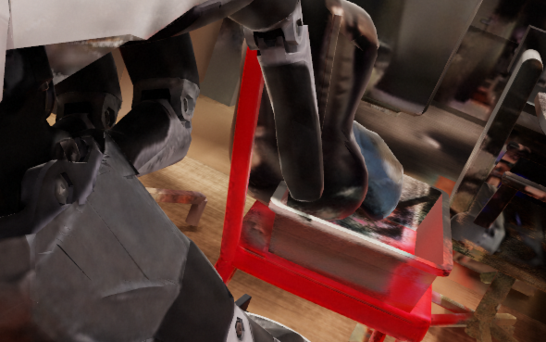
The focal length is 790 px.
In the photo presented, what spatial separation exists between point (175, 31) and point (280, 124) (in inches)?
3.01

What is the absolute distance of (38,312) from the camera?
8.6 centimetres

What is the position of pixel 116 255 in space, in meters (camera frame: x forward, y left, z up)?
(0.099, 0.020, -0.011)

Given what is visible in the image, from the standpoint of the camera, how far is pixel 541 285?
1.976m

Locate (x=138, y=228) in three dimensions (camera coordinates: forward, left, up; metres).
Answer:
(0.106, 0.018, -0.008)

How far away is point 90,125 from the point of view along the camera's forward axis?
0.170 m

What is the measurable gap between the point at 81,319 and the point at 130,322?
0.033 ft

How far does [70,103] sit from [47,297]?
9.6 cm

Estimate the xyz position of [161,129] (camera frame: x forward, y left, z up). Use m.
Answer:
(0.159, 0.022, 0.008)

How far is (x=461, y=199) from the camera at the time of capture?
78.38 inches

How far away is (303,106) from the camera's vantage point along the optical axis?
19.0 cm

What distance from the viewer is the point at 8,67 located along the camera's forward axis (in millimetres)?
93

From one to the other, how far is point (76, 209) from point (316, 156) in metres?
0.108

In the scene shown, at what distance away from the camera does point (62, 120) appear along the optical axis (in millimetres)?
170

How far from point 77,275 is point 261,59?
103 millimetres

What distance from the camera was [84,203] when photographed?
9.7 cm

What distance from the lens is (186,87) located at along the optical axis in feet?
0.552
